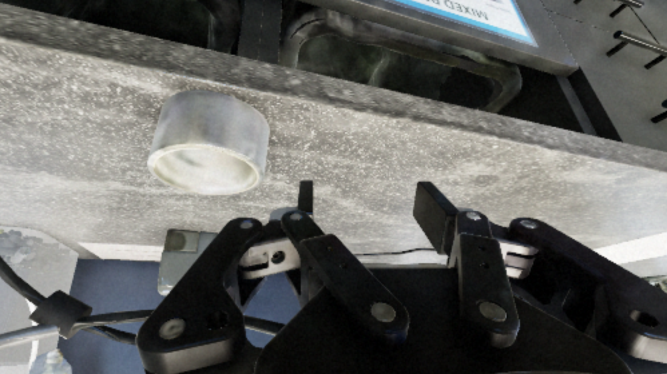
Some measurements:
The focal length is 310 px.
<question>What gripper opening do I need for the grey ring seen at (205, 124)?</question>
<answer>3.3 inches</answer>
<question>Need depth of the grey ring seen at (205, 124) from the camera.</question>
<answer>8.6 inches</answer>
